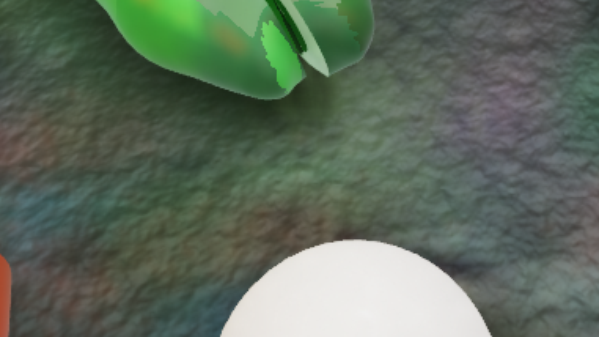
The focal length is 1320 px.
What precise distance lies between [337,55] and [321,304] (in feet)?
0.141

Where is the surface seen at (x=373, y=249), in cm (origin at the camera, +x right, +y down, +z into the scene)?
(0.8, 0.9, 15.2)

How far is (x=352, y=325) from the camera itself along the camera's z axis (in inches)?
5.58

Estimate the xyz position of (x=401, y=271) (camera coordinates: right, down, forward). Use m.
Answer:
(0.011, 0.012, 0.148)

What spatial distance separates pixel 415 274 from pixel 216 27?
0.144ft

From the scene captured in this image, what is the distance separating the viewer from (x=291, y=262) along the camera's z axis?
154mm

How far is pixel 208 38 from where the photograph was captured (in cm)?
17.1

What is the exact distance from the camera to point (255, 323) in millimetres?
149

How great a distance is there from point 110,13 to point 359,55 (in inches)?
1.38

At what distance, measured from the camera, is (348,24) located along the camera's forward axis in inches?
6.67

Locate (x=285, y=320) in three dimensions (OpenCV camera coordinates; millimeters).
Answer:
(-2, 17, 145)

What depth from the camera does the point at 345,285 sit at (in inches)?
5.70

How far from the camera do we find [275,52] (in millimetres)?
171

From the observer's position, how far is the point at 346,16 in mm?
169

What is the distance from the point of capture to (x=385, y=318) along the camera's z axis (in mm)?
142
